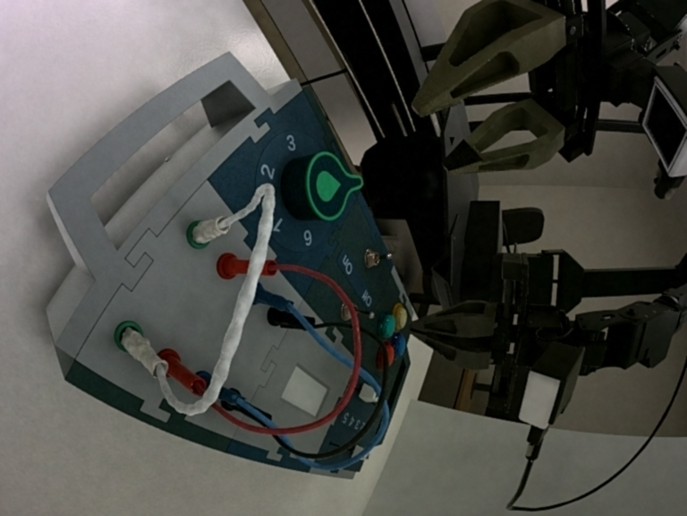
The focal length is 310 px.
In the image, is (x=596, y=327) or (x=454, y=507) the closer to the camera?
(x=596, y=327)

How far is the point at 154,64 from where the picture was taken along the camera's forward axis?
0.162 metres

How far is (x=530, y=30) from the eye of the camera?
0.289 feet

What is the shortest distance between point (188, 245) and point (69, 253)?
0.305 feet

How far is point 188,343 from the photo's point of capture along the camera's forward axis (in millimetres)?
127

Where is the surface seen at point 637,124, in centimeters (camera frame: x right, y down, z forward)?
(86.9, -39.3, 54.8)

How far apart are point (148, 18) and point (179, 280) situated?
0.203 metres

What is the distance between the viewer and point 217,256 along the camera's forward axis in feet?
0.465

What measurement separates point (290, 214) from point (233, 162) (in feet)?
0.168

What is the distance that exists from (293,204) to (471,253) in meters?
0.351

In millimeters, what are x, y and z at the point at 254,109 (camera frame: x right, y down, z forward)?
(-50, -83, 154)

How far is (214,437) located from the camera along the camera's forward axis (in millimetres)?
136

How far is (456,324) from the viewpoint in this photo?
0.839ft

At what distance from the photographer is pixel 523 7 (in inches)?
3.72

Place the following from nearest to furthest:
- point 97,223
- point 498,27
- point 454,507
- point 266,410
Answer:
point 97,223 < point 498,27 < point 266,410 < point 454,507

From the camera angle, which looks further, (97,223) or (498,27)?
(498,27)

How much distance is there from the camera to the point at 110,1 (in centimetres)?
11.6
